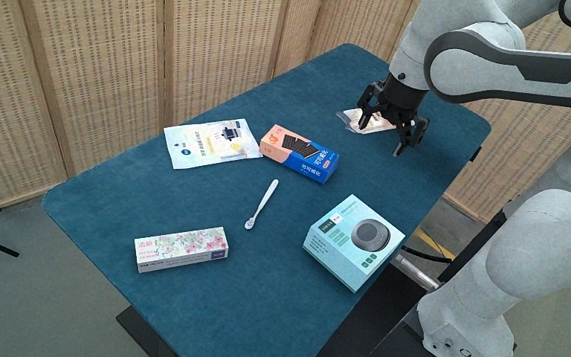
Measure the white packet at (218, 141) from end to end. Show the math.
Real size ≈ 25.7 cm
Edges: (168, 149), (253, 136)
Size in pixels = sqrt((253 - 168)^2 + (149 - 136)^2) = 86 px
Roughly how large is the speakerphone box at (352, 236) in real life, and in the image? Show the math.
Real size ≈ 18.6 cm
Edges: (325, 268), (375, 212)
Size in pixels = sqrt((375 - 325)^2 + (268 - 212)^2) = 75 px
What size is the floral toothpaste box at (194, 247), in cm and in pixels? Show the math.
Real size ≈ 19.7 cm
Edges: (136, 256), (227, 243)
Size in pixels = sqrt((227 - 136)^2 + (256 - 243)^2) = 92 px
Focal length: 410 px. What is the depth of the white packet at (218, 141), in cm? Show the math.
Depth = focal length * real size / size in pixels = 410 * 25.7 / 86 = 122.5 cm
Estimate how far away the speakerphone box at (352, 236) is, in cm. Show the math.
Depth = focal length * real size / size in pixels = 410 * 18.6 / 75 = 101.7 cm
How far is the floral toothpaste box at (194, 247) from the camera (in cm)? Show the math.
Depth = focal length * real size / size in pixels = 410 * 19.7 / 92 = 87.8 cm
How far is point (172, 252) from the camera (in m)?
0.894
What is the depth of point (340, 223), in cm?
97.4
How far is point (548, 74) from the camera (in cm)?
49.4
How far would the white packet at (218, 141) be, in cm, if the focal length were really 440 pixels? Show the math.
Depth = focal length * real size / size in pixels = 440 * 25.7 / 86 = 131.5 cm
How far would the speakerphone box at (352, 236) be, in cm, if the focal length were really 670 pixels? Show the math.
Depth = focal length * real size / size in pixels = 670 * 18.6 / 75 = 166.2 cm
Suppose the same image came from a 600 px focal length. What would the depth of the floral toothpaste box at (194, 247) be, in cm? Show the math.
Depth = focal length * real size / size in pixels = 600 * 19.7 / 92 = 128.5 cm
